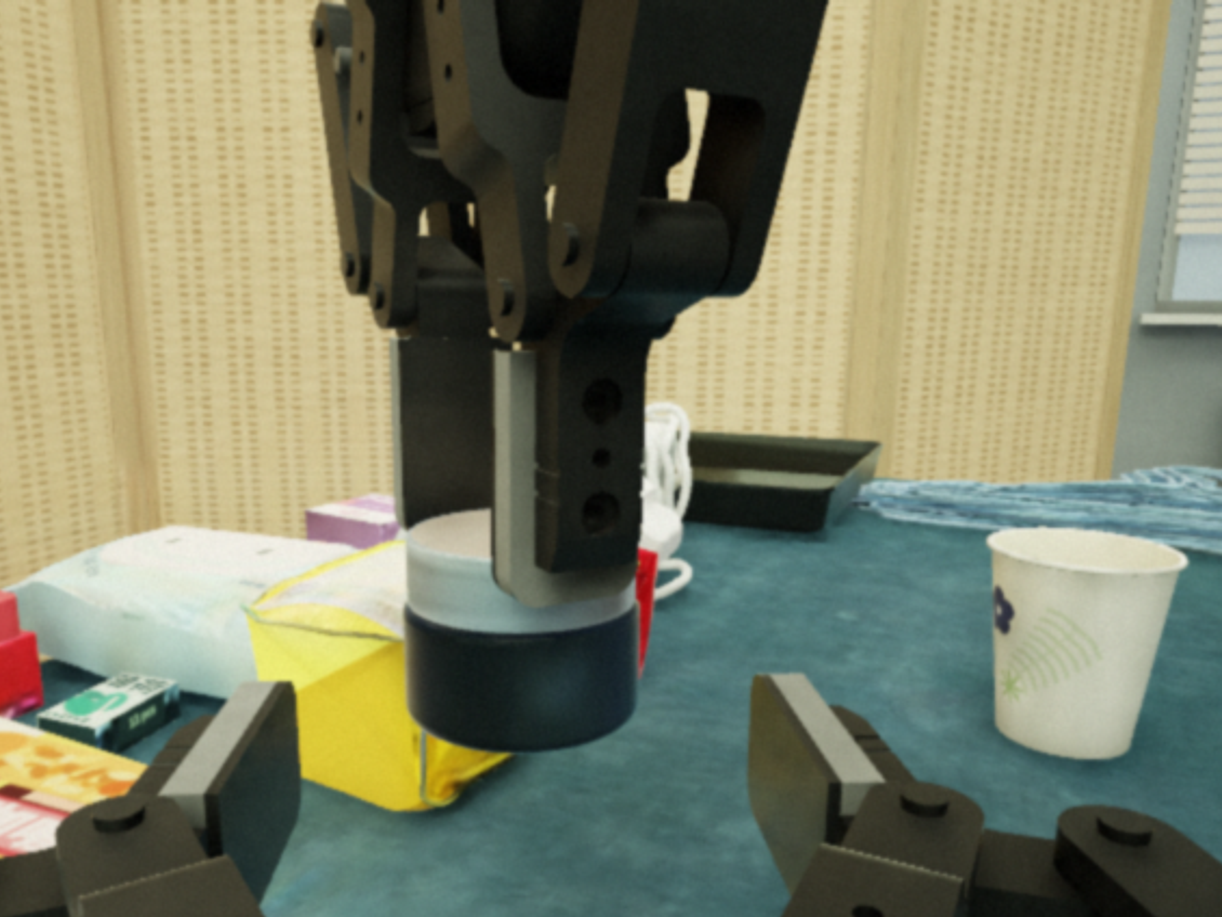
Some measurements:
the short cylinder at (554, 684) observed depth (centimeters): 16.0
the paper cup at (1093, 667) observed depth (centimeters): 40.6
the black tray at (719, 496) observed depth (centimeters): 80.8
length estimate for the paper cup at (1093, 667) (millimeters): 103
